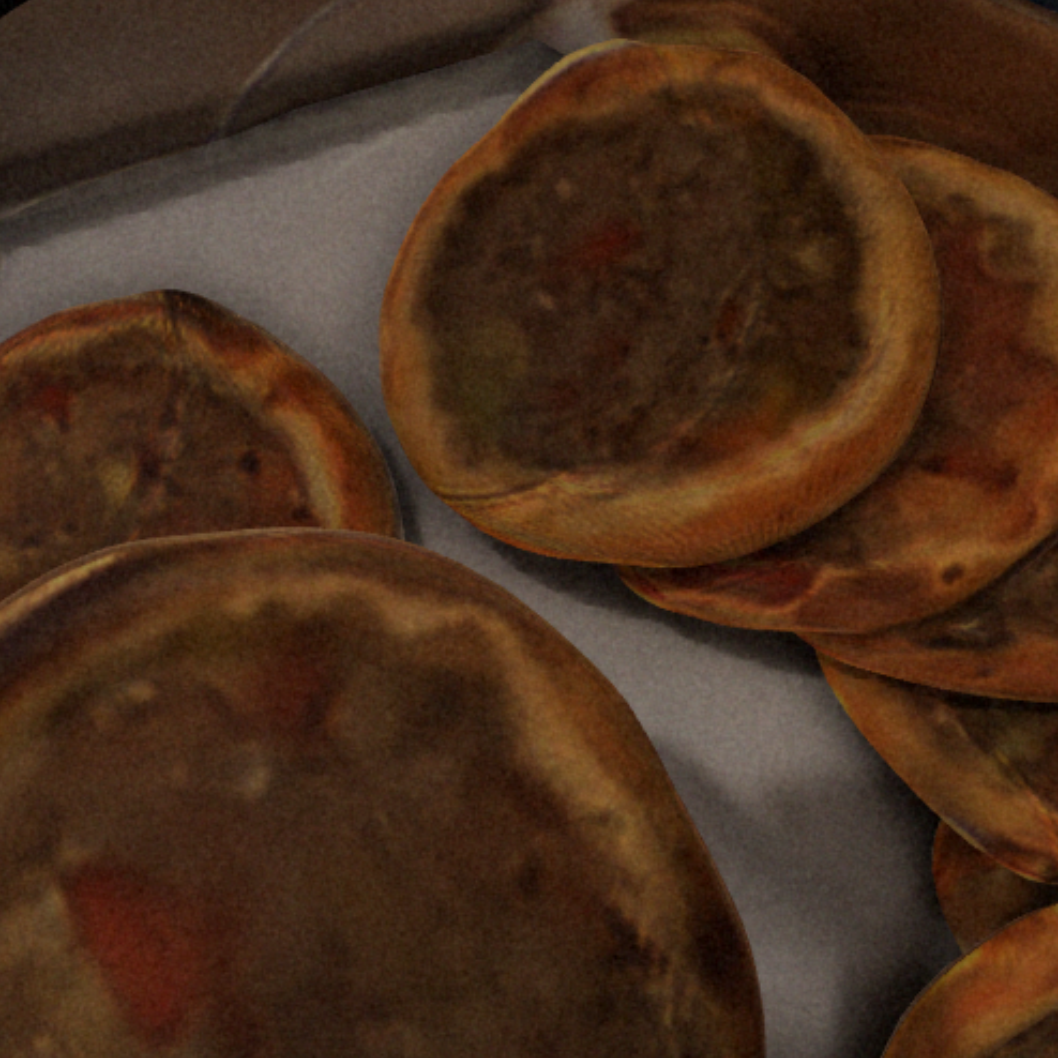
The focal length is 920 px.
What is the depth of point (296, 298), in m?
0.19
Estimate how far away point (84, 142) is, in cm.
18.6
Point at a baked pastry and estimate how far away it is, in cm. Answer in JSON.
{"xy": [583, 358], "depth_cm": 16.9}
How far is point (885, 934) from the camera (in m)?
0.18
